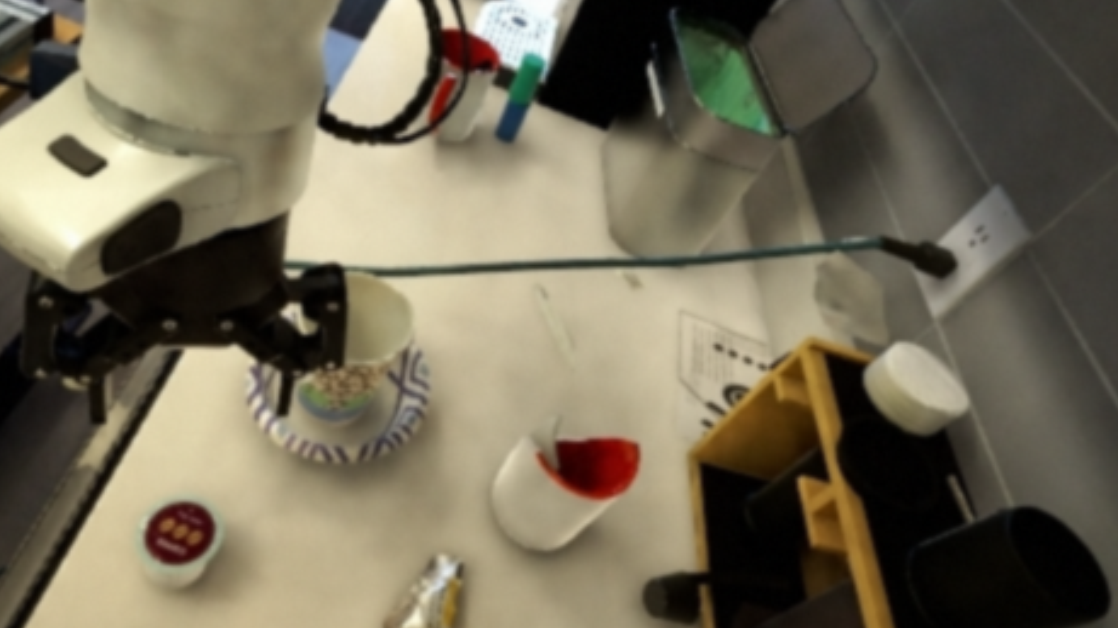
farther target (the grey bin at (653, 175), the foil packet at (437, 590)): the grey bin
width (the white mug at (542, 515)): 3.2 in
viewer distance to the white mug at (542, 515): 22.2 in
